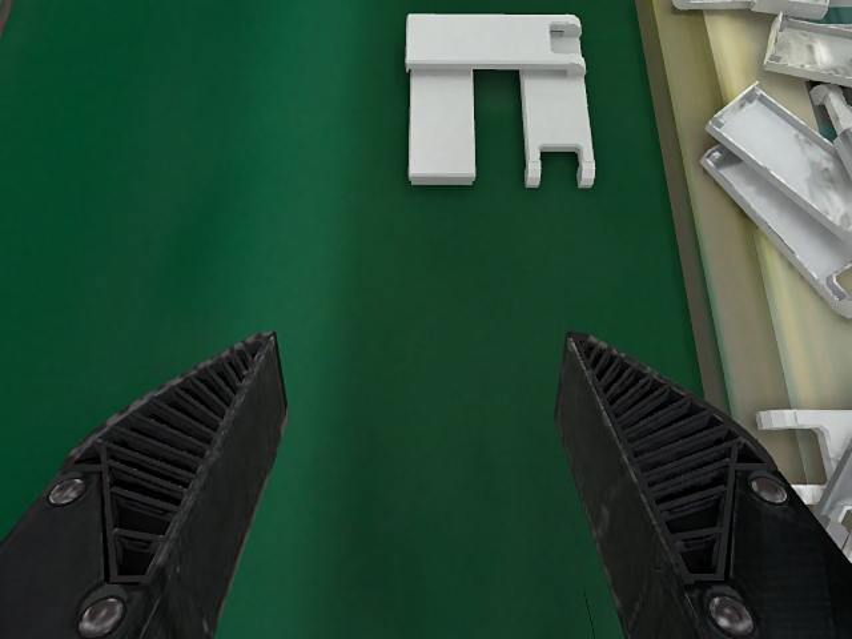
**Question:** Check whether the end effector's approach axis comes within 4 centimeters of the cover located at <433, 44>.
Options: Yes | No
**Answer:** No

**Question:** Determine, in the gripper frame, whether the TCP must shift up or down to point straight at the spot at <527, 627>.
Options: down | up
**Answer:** down

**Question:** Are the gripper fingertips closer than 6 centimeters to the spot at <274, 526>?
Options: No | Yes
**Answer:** No

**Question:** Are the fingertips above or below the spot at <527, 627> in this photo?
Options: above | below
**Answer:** above

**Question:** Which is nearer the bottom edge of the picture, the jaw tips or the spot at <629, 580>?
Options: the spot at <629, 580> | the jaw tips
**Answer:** the spot at <629, 580>

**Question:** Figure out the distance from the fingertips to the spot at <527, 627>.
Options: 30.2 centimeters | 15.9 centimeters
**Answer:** 15.9 centimeters

